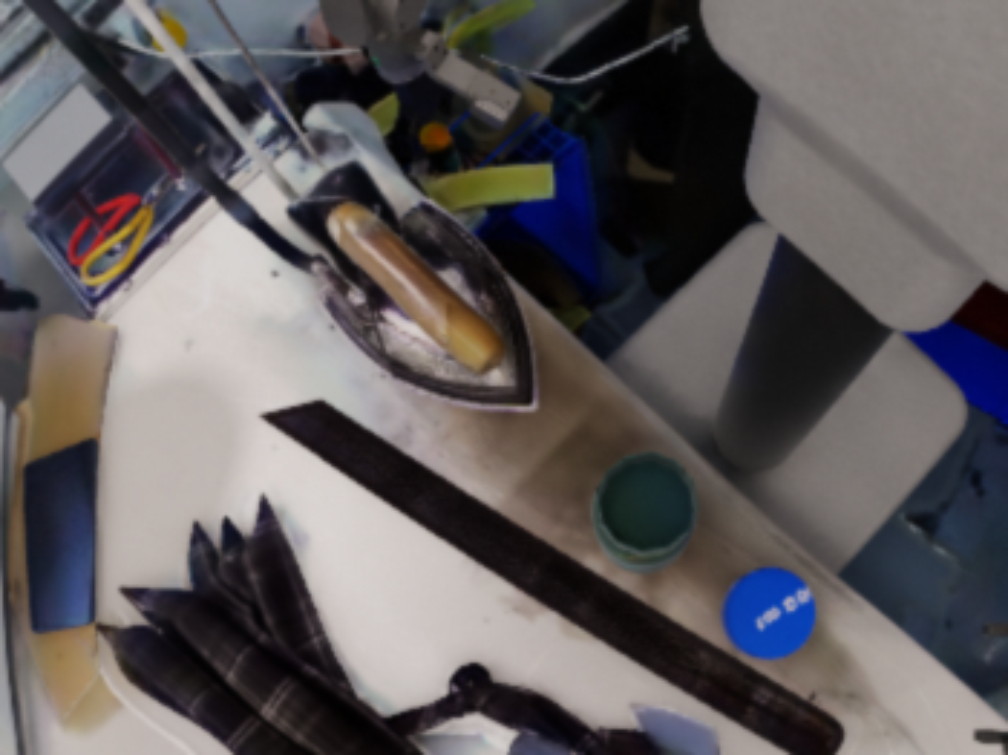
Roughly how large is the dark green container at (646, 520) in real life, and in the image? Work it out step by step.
Real size ≈ 7.3 cm
Opposite edges: (590, 512), (696, 512)
Apparent size = 696 − 590 = 106 px
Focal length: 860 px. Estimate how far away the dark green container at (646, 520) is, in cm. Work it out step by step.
Depth = focal length × real size ÷ apparent size = 860 × 7.3 ÷ 106 = 59.2 cm
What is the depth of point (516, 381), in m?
0.728
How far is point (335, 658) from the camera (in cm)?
69.8
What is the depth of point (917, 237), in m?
0.431
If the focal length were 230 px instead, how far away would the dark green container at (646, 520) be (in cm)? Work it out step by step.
Depth = focal length × real size ÷ apparent size = 230 × 7.3 ÷ 106 = 15.8 cm
